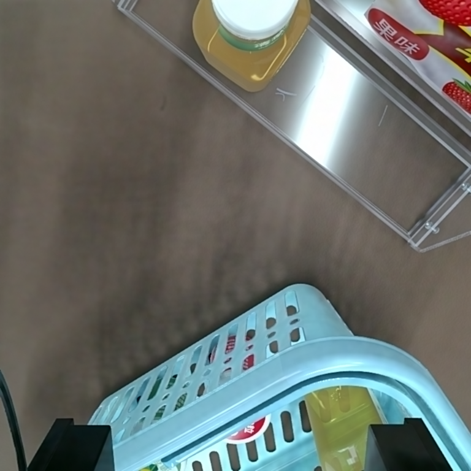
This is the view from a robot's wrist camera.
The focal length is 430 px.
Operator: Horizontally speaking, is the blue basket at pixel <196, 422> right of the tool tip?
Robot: nope
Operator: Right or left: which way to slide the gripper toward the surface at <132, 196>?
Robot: left
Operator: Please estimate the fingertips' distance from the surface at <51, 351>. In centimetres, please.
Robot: 34.7
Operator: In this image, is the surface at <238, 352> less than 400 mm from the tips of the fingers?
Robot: yep
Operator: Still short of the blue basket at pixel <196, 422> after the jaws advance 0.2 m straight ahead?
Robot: nope
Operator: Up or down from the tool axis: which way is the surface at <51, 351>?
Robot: down
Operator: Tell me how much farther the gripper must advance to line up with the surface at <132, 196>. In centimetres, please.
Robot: 26.3
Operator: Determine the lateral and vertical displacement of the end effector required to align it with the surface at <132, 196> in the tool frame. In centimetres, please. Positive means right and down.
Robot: [-9.1, -1.9]
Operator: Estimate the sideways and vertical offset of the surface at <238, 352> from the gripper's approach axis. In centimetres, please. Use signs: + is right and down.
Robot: [0.1, 8.3]
